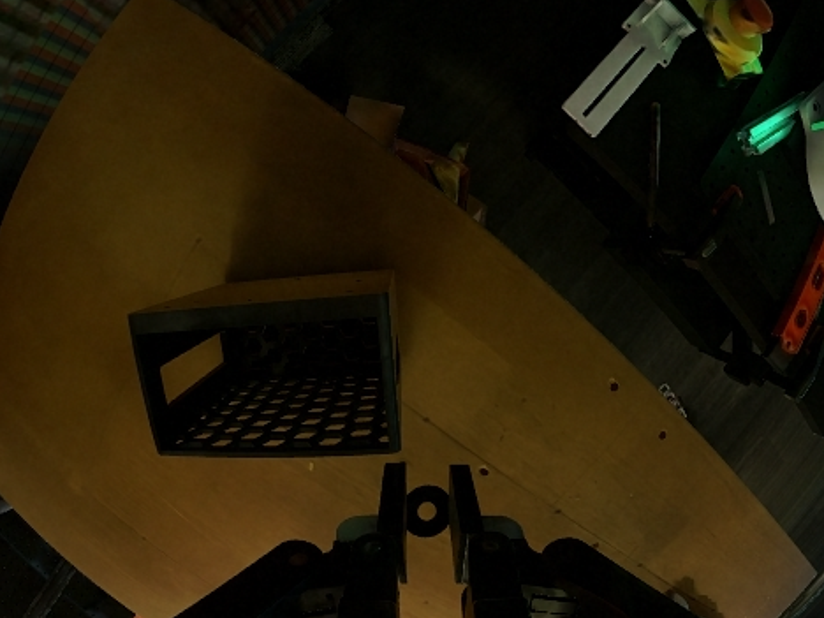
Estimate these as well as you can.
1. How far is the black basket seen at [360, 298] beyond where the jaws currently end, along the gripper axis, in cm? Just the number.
6.1
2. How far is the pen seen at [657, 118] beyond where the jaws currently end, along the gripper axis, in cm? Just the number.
25.2
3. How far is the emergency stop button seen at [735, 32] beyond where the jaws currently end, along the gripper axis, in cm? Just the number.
20.2
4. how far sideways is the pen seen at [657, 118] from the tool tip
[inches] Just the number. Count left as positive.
-8.7
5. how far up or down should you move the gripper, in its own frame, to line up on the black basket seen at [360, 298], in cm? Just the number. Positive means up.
5.2
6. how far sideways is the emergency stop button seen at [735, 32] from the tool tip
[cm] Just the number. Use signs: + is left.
-28.6
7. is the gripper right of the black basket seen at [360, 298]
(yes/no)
yes
